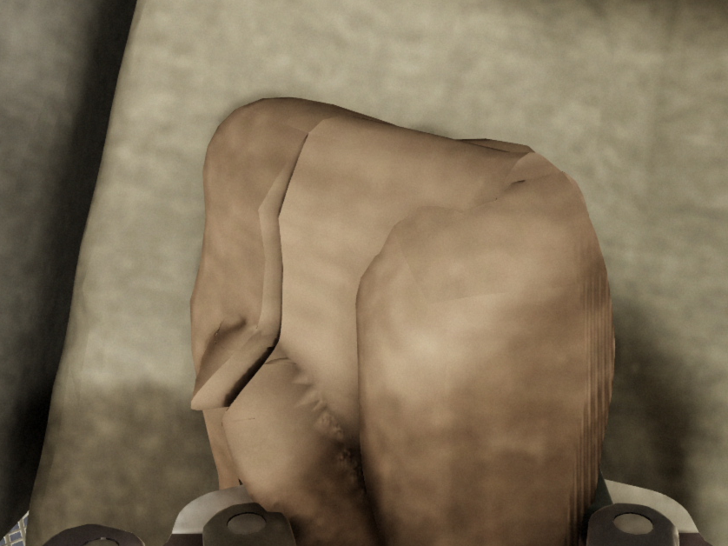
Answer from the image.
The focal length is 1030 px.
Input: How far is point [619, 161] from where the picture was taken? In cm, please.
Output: It's roughly 23.7 cm from the lens.
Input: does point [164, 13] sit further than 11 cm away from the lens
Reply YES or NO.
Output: YES
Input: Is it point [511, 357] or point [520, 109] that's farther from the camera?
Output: It would be point [520, 109].
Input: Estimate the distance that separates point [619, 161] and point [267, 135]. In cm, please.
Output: Best guess: 10.2 cm.
